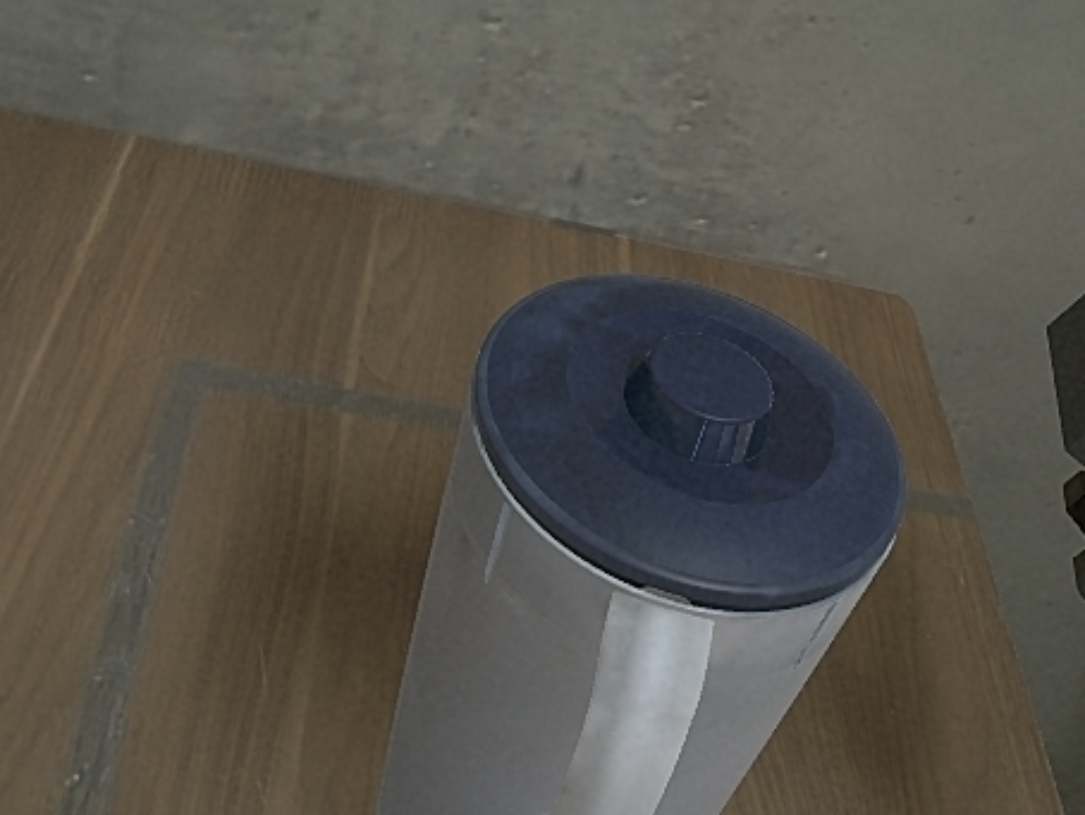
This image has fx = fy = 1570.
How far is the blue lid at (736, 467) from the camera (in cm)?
53.3
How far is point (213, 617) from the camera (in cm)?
76.2
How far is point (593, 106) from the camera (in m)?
1.041
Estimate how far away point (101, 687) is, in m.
0.716
